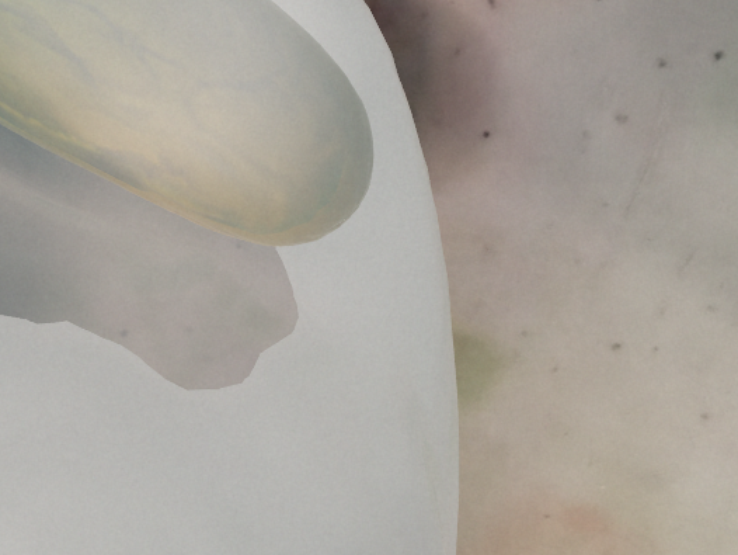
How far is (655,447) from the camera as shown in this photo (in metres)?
0.209

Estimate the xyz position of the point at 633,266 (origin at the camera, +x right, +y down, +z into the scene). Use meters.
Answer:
(0.066, -0.004, 0.205)

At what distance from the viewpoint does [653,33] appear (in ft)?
0.655

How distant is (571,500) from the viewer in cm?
21.0

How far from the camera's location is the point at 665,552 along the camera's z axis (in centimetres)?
21.1

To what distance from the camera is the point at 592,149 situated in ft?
0.664

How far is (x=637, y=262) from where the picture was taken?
20.5 centimetres

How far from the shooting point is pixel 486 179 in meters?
0.203

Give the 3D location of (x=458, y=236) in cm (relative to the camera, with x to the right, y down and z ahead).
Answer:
(2.2, -1.1, 20.4)

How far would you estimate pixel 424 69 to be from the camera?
0.201m

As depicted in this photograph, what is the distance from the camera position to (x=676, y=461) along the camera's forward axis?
20.9 centimetres
